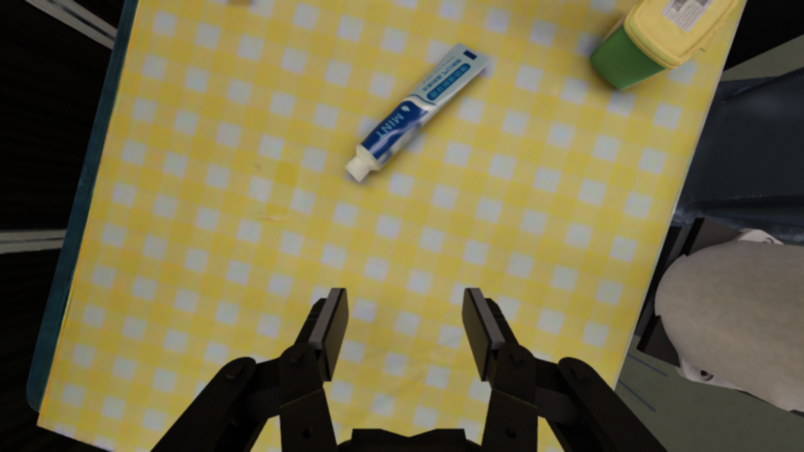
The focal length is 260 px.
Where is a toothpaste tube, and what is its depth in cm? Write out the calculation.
Position in the image: (425, 102)
Edge pixels: (363, 162), (474, 51)
Span in pixels = √((474 − 363)² + (162 − 51)²) = 157 px
Physical span ≈ 18.2 cm
Depth = focal length × physical span / span in pixels = 260 × 18.2 / 157 = 30.1 cm
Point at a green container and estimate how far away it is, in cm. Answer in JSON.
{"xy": [669, 44], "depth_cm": 23.2}
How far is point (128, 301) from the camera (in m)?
0.33
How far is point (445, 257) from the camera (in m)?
0.31
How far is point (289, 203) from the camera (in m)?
0.32
